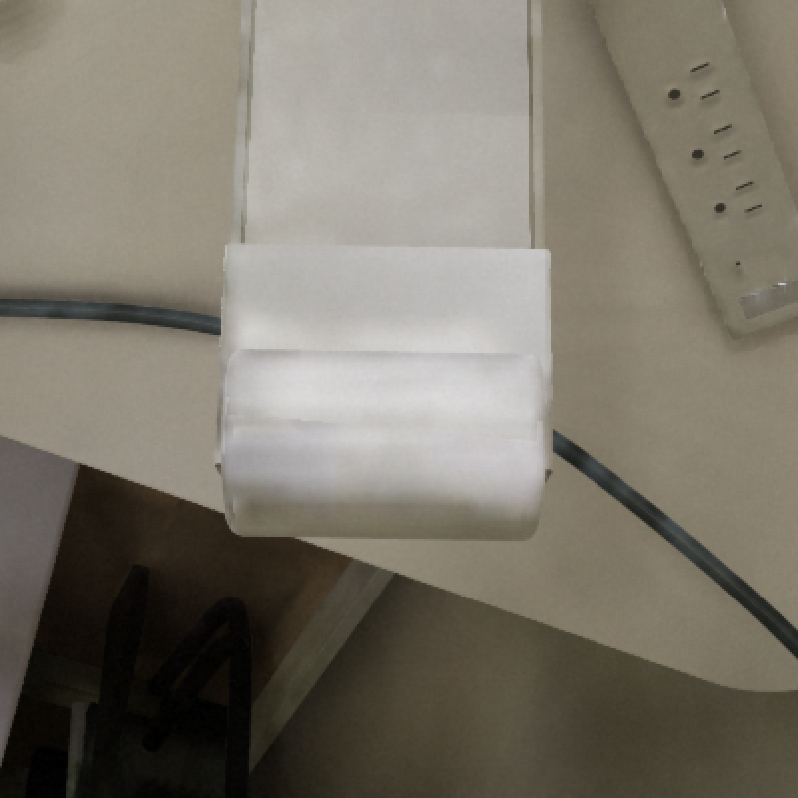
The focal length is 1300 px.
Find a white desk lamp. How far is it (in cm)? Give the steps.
Pixel: (437, 288)
Edge pixels: (225, 270), (548, 270)
Apparent size = 548 - 225 = 323 px
Actual size ≈ 3.4 cm
Distance from the camera = focal length × actual size / apparent size = 1300 × 3.4 / 323 = 13.7 cm
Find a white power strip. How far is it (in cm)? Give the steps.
Pixel: (747, 250)
Edge pixels: (662, 173), (767, 128)
Apparent size = √((767 - 662)² + (173 - 128)²) = 114 px
Actual size ≈ 4.3 cm
Distance from the camera = focal length × actual size / apparent size = 1300 × 4.3 / 114 = 49.0 cm
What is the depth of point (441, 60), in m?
0.145
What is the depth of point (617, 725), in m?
1.078
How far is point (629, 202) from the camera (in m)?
0.564
